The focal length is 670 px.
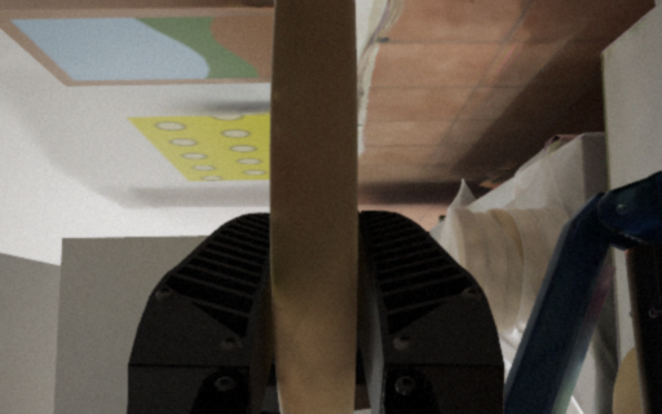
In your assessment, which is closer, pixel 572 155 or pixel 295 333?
pixel 295 333

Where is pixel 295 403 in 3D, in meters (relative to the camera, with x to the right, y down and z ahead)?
(-0.008, 0.045, 0.155)

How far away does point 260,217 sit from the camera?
0.17 metres

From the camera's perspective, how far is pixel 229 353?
4.91 inches

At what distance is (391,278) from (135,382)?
5.6 centimetres

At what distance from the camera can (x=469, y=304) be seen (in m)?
0.14

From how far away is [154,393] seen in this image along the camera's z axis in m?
0.12

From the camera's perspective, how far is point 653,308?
419 millimetres

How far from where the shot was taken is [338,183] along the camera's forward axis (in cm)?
13.9

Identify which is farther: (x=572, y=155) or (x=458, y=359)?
(x=572, y=155)

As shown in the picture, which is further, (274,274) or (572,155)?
(572,155)

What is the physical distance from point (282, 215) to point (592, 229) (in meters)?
0.35

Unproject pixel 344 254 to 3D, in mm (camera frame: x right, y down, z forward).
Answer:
(3, 10, 141)

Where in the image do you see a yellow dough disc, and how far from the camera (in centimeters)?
(327, 237), 13.8 centimeters

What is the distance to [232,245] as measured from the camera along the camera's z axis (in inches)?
6.24

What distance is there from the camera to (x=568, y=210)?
0.79 metres

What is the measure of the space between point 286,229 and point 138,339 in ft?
0.12
